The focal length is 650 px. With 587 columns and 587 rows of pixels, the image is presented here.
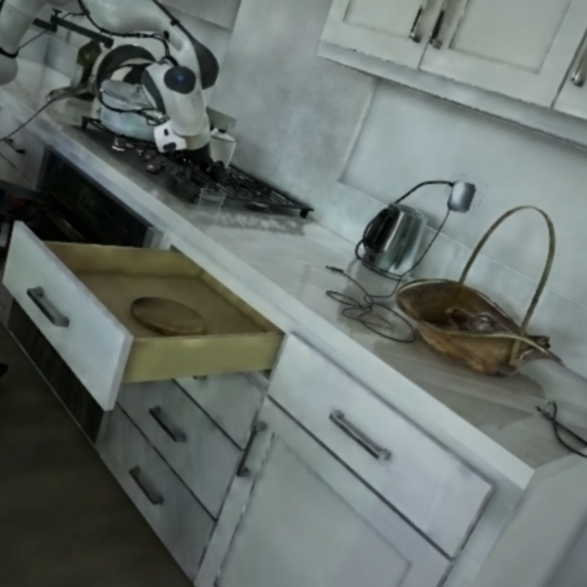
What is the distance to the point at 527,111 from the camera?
1389 mm

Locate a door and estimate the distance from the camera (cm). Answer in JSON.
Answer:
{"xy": [330, 566], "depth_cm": 132.7}

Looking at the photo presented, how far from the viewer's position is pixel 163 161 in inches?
79.65

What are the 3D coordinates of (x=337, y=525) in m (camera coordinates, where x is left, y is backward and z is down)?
(-0.090, -1.316, 0.475)

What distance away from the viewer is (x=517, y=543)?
1197 mm

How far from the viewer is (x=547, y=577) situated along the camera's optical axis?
1.562 meters

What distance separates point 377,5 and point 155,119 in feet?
2.386

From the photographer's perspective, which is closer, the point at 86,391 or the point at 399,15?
the point at 399,15

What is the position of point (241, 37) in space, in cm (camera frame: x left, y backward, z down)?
(19.5, -245.7, -96.9)

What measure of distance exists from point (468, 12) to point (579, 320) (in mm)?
766

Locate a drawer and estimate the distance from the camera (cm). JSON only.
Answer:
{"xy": [325, 397], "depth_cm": 133.2}

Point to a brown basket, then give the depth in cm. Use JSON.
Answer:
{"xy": [508, 354], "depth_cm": 132.3}

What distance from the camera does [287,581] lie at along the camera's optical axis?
1.413 meters

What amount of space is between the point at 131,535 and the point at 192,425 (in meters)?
0.490

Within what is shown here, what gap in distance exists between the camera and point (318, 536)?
1.350 meters

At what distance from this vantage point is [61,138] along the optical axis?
2.122 metres

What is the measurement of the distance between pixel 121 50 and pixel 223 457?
1878mm

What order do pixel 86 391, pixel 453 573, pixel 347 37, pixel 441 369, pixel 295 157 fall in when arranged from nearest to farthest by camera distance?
pixel 453 573 → pixel 441 369 → pixel 347 37 → pixel 86 391 → pixel 295 157

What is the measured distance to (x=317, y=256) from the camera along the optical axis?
176.6cm

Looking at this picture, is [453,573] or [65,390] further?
[65,390]
